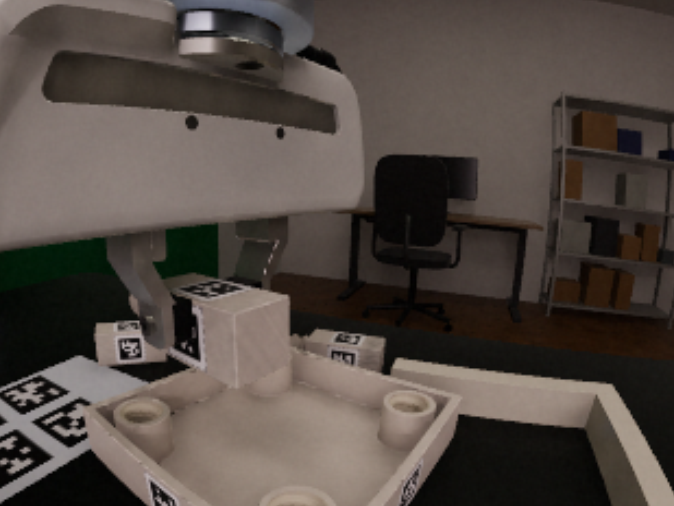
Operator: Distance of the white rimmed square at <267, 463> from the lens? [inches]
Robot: 7.8 in
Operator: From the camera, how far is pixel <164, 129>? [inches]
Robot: 4.6 in
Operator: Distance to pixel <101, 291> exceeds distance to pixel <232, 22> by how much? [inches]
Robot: 16.0 in
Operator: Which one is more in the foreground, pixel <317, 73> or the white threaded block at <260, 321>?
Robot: the white threaded block at <260, 321>
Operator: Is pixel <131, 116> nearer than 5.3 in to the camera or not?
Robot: yes
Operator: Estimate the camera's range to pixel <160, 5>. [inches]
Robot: 3.8 in
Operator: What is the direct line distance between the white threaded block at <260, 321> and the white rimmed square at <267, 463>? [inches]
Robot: 4.2 in
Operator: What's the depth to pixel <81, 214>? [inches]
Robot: 3.8 in
